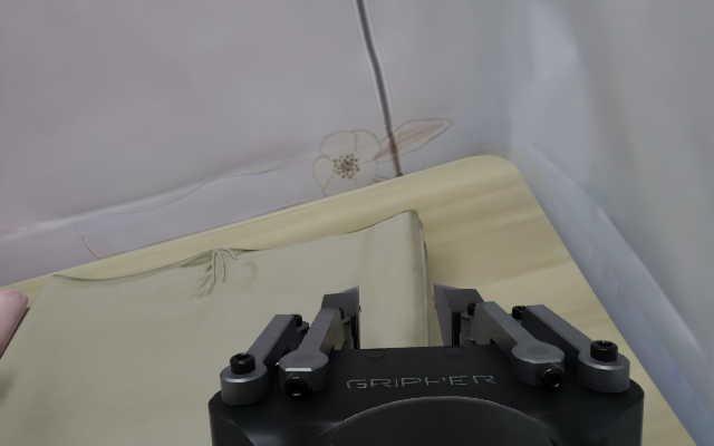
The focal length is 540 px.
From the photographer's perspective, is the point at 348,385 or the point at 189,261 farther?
the point at 189,261

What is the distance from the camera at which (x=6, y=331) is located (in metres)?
0.34

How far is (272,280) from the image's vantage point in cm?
31.0

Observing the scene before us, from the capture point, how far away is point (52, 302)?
33.9cm

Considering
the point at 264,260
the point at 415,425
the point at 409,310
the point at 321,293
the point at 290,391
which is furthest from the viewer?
the point at 264,260

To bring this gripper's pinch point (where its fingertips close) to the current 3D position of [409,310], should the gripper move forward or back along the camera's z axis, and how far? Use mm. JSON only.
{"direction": "forward", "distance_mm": 29}

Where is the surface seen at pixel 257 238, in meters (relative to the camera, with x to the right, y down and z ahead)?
(-0.073, 0.011, 0.394)

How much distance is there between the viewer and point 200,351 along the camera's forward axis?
0.29 m

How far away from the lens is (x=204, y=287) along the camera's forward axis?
1.055 ft

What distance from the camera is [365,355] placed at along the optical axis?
0.14m

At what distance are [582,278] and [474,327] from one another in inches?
6.66

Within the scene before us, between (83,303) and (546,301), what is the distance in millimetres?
277

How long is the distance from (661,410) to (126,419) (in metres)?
0.25

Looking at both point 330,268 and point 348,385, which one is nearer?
point 348,385

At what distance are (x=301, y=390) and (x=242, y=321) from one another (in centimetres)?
18.9

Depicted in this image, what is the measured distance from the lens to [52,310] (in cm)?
33.4

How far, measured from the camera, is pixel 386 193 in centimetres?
39.4

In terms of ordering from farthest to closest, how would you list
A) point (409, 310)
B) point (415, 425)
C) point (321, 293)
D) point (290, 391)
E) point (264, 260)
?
point (264, 260)
point (321, 293)
point (409, 310)
point (290, 391)
point (415, 425)

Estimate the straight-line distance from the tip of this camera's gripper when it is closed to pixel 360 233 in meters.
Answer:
0.08

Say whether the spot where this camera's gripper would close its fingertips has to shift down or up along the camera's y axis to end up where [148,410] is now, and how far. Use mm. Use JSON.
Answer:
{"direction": "down", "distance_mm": 66}

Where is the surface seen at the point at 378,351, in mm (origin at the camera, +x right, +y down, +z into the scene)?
(6, 33, 137)

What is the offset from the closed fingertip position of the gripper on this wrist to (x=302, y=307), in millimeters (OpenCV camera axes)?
(-45, 17, 56)

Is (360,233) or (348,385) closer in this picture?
(348,385)

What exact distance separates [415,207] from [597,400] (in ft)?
0.89

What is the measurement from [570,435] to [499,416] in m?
0.03

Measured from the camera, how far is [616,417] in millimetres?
104

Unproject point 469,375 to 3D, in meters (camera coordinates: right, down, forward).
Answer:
(0.026, 0.035, 0.122)
